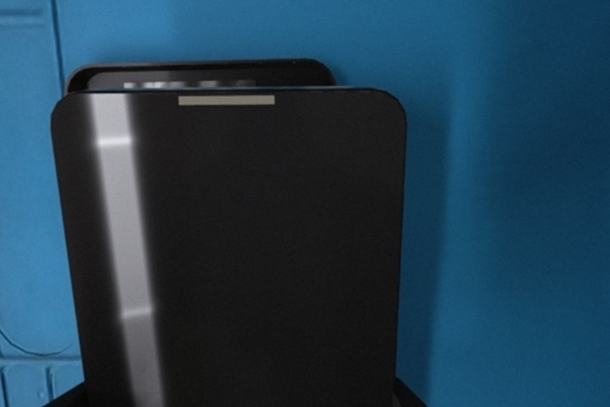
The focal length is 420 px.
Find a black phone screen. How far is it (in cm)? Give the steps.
Pixel: (236, 317)
Opposite edges: (70, 279), (399, 279)
Size in pixels = 399 - 70 = 329 px
True size: about 6.8 cm
Depth = focal length * true size / size in pixels = 420 * 6.8 / 329 = 8.7 cm
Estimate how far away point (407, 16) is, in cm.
11.3
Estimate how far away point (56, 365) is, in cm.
13.3
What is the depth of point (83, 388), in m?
0.092
